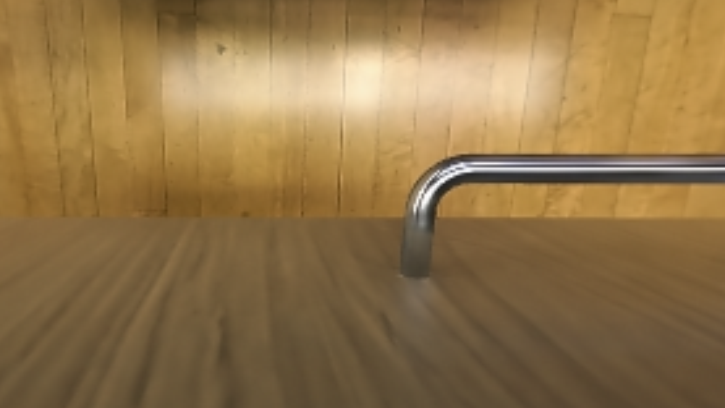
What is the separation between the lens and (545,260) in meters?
0.170

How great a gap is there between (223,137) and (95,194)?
0.237m

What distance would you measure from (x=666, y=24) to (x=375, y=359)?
101.1 centimetres

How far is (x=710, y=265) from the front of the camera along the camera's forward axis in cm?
17.6

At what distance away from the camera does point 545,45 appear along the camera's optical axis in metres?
0.925

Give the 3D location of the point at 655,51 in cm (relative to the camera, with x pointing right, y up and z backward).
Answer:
(42.0, 22.5, -96.6)

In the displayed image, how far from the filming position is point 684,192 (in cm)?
102.4

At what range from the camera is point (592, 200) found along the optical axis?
991 millimetres

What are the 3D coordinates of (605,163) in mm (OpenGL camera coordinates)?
(55, 8, -149)

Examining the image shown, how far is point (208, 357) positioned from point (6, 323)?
4.6 cm

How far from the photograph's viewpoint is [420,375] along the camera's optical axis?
90 millimetres

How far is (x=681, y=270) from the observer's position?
16.8 centimetres

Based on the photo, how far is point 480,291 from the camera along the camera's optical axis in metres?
0.136

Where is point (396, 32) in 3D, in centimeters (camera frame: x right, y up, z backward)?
(2.8, 25.7, -86.8)

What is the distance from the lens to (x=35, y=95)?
2.461ft
